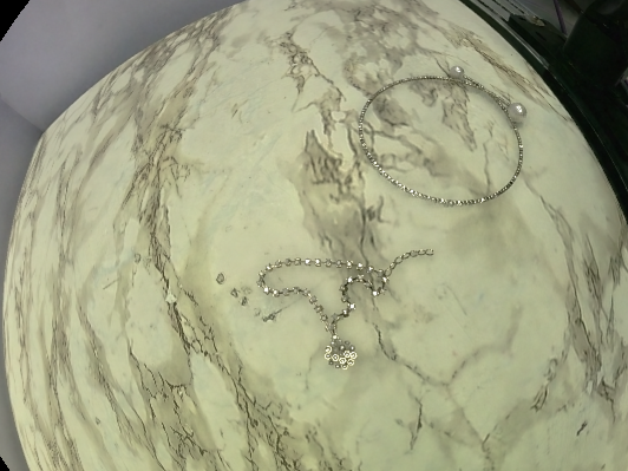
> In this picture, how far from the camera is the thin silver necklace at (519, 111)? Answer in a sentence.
The depth is 5.0 inches.
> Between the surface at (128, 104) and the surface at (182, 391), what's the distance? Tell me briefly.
roughly 11.4 inches
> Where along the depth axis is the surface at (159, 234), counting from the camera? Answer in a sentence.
It's about 6.3 inches away.
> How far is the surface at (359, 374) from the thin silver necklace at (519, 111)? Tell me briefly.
7.2 inches or so.
